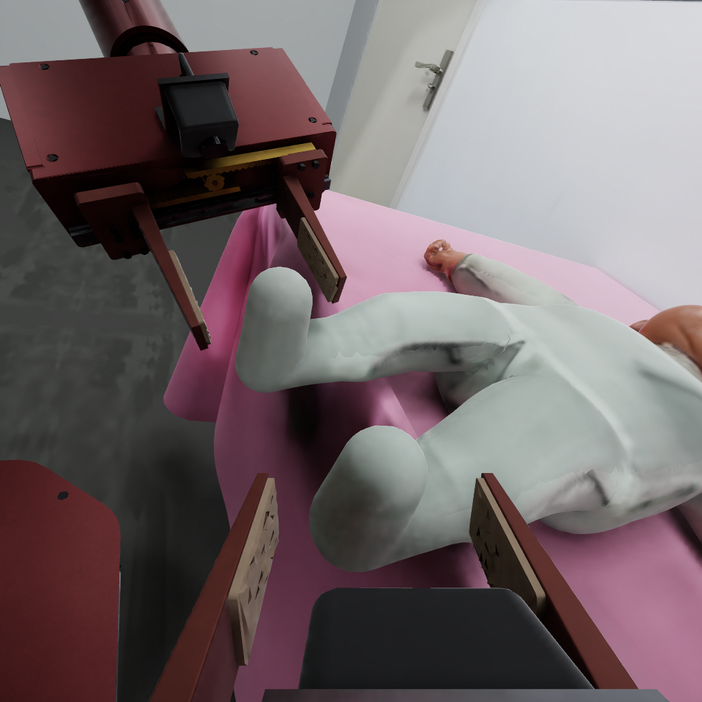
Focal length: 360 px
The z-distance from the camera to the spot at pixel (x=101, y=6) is 200 millimeters.
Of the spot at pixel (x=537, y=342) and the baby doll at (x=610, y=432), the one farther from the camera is the spot at pixel (x=537, y=342).
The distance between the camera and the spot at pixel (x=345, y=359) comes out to 194 millimeters.
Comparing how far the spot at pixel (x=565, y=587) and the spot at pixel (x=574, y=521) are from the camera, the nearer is the spot at pixel (x=565, y=587).
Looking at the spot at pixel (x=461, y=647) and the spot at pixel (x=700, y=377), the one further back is the spot at pixel (x=700, y=377).
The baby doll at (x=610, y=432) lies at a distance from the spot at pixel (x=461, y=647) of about 183 millimeters.
